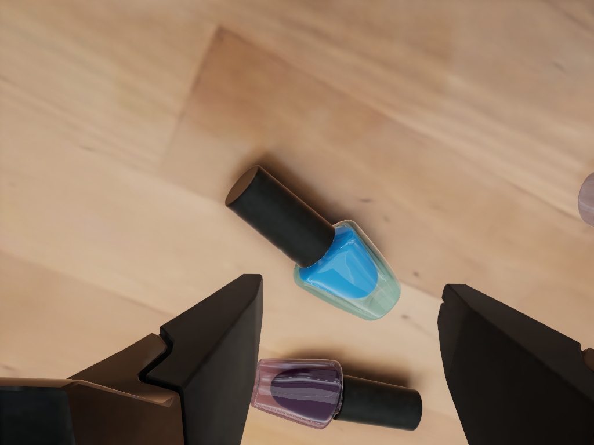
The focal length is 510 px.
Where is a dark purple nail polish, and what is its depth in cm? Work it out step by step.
Pixel: (301, 401)
Opposite edges: (292, 421), (304, 358)
Size in pixels = √((304 - 292)² + (421 - 358)²) = 64 px
Actual size ≈ 2.3 cm
Distance from the camera = focal length × actual size / size in pixels = 510 × 2.3 / 64 = 18.3 cm
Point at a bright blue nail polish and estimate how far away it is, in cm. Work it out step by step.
Pixel: (363, 293)
Opposite edges: (327, 303), (378, 250)
Size in pixels = √((378 - 327)² + (303 - 250)²) = 74 px
Actual size ≈ 2.3 cm
Distance from the camera = focal length × actual size / size in pixels = 510 × 2.3 / 74 = 15.9 cm
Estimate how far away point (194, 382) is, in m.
0.062
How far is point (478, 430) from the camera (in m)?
0.086
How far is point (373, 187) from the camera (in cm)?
16.1
